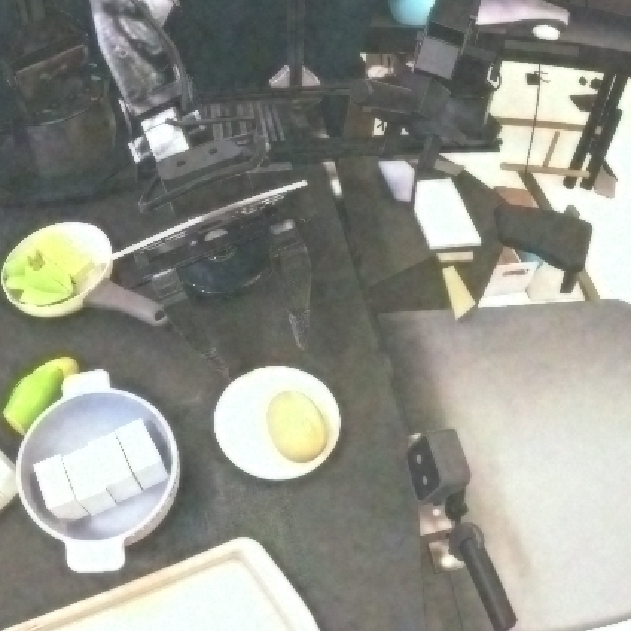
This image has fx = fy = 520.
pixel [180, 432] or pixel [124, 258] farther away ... pixel [180, 432]
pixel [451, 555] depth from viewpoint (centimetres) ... 35.0
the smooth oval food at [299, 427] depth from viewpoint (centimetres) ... 36.6
